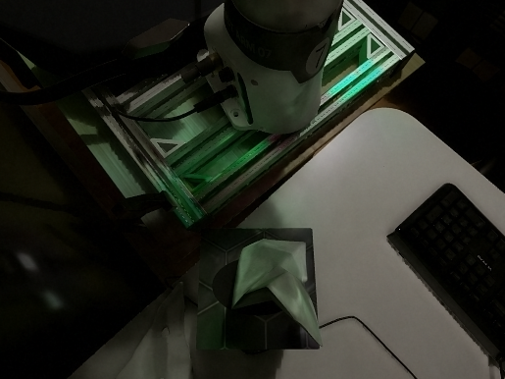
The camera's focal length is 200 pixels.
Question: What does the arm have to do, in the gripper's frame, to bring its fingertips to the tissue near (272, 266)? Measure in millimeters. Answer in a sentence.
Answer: Move the gripper 3 millimetres left, 17 millimetres up and 77 millimetres forward.

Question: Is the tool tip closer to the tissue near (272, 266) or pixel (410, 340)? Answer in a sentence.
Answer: That's the tissue near (272, 266).

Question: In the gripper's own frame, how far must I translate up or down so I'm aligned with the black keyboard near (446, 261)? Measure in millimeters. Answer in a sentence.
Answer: The up/down offset of the black keyboard near (446, 261) from the tool axis, in the tool frame, is 24 millimetres down.

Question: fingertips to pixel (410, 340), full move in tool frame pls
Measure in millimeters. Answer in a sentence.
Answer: Using the gripper's own axes, the move from the fingertips to pixel (410, 340) is 208 millimetres right, 142 millimetres down and 222 millimetres forward.

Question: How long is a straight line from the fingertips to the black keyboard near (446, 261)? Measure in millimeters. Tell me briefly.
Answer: My estimate: 353 millimetres.

